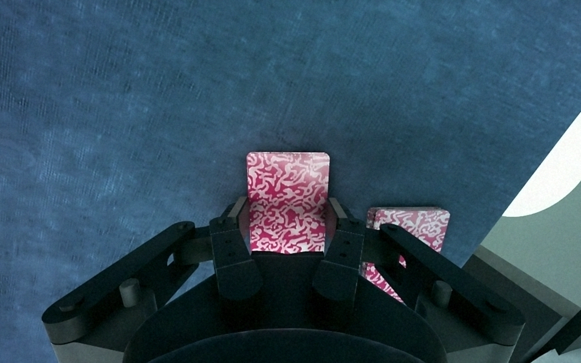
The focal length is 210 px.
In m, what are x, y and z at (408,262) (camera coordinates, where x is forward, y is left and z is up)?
(0.088, -0.050, -0.034)

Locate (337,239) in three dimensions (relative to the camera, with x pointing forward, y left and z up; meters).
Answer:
(0.086, -0.020, -0.024)

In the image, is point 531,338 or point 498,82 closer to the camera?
point 498,82

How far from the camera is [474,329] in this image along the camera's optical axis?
0.062 m

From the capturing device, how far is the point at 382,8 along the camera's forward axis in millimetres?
131

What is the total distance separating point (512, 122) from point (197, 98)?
228 millimetres

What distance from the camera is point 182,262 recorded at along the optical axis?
10.4 cm

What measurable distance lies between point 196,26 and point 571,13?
242mm

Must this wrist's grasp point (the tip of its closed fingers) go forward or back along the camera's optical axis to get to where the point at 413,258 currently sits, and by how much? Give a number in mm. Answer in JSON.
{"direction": "back", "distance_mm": 70}

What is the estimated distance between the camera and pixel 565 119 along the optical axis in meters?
0.152

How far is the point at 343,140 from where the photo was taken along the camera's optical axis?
153mm

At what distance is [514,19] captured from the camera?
13.4 centimetres

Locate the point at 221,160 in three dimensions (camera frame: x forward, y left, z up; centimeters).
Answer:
(15.6, 5.2, 1.6)

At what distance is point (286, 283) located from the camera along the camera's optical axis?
0.070 meters

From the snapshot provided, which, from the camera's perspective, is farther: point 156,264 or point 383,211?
point 383,211

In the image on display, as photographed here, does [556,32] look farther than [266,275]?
Yes

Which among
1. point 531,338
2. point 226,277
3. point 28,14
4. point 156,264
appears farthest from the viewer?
point 531,338

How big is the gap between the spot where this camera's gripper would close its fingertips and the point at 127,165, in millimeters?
125

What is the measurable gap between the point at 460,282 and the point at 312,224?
0.314ft

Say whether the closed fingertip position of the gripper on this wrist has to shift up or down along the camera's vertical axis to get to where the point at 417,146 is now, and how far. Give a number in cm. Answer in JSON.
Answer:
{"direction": "up", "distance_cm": 4.8}

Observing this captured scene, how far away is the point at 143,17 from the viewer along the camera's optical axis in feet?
0.428

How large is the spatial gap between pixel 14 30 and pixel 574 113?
1.263ft

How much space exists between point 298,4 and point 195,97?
0.292 ft

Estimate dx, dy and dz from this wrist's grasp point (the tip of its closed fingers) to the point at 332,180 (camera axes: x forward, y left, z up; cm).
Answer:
(0.6, -3.5, 2.3)

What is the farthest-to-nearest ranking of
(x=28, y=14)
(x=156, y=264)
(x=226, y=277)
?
(x=28, y=14) → (x=156, y=264) → (x=226, y=277)

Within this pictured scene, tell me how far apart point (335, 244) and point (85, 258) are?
0.219 metres

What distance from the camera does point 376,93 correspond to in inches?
5.70
